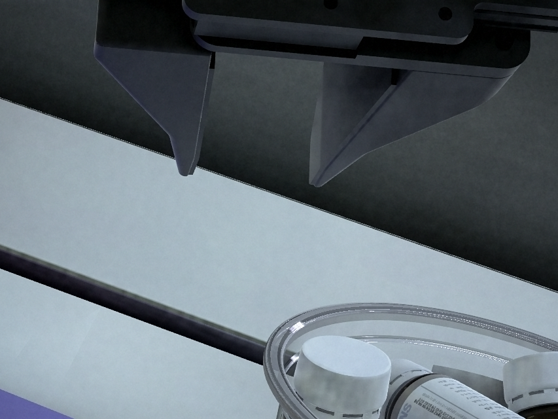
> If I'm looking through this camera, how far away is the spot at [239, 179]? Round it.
As far as I can tell, the spot at [239, 179] is 78 cm from the camera.
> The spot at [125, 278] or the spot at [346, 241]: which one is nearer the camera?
Of the spot at [125, 278] and the spot at [346, 241], the lower depth value goes to the spot at [125, 278].
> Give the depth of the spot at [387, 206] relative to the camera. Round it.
Seen from the camera, the spot at [387, 206] lies at a depth of 76 cm.
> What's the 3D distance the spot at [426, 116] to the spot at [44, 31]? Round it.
distance from the spot at [426, 116] to the spot at [44, 31] is roughly 48 cm
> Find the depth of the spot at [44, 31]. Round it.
From the lens, the spot at [44, 31] is about 79 cm away.
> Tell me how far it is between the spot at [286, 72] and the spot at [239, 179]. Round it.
The distance from the spot at [286, 72] to the spot at [239, 179] is 5 cm.
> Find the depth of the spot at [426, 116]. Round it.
Looking through the camera, the spot at [426, 116] is about 33 cm away.
